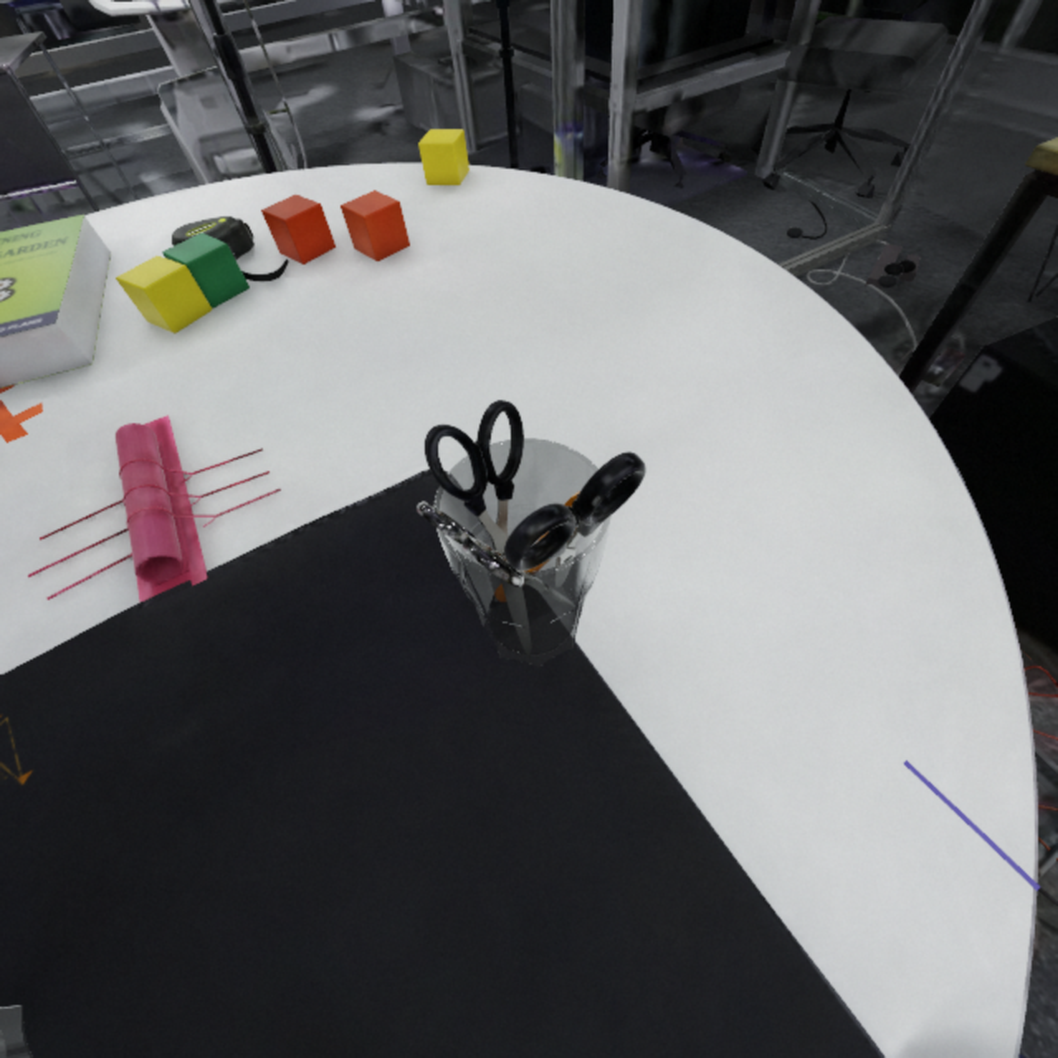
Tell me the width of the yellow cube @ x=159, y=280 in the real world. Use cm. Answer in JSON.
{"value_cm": 6.8}
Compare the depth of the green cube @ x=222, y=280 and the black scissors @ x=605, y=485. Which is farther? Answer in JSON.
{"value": "green cube"}
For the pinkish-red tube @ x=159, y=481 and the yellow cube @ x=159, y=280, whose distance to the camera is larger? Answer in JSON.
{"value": "yellow cube"}
